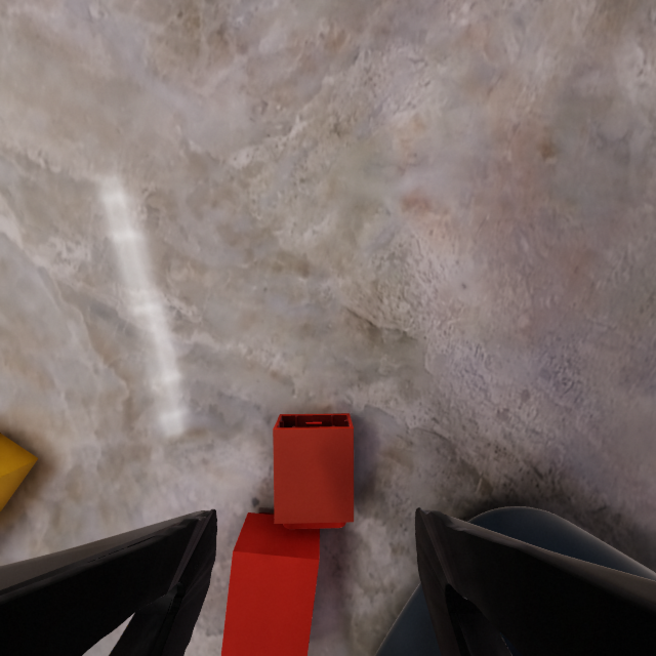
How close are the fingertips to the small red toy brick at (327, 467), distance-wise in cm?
4.3
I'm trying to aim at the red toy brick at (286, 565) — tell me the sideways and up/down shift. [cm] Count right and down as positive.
[-1.3, 3.3]
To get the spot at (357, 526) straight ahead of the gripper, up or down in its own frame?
down
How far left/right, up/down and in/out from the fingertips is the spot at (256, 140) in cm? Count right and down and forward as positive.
[-2.9, -13.7, 3.9]
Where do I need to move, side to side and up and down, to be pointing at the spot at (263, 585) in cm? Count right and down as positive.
[-2.1, 4.0]
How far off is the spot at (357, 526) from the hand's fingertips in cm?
7.5
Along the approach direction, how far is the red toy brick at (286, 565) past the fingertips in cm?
3.9
